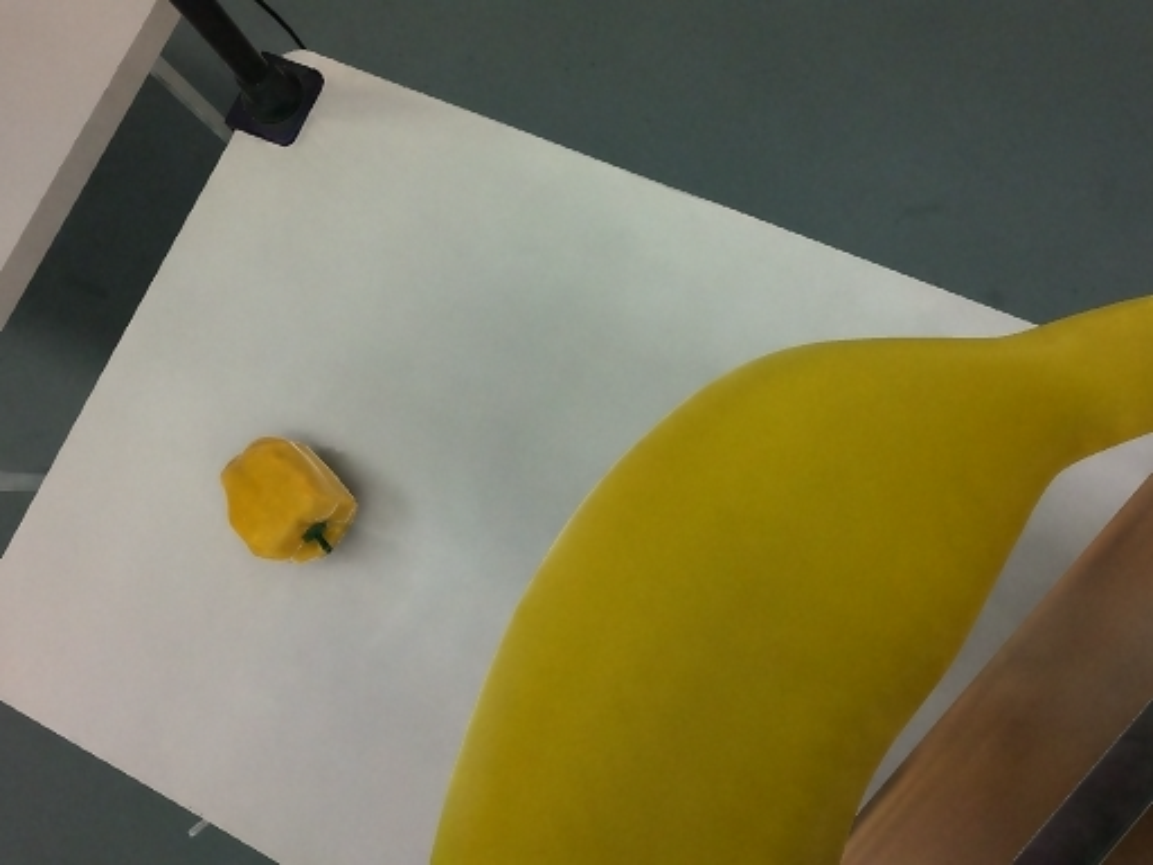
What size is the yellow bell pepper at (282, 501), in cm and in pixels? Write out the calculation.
Physical span ≈ 9.5 cm
Edges: (241, 452), (327, 553)
Span in pixels = sqrt((327 - 241)^2 + (553 - 452)^2) = 133 px
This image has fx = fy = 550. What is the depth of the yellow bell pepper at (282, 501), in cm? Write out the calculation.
Depth = focal length * physical span / span in pixels = 550 * 9.5 / 133 = 39.3 cm
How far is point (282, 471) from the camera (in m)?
0.378
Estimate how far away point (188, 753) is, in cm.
41.9
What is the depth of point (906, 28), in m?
1.249
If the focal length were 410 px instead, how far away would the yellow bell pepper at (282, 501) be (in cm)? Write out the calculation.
Depth = focal length * physical span / span in pixels = 410 * 9.5 / 133 = 29.3 cm
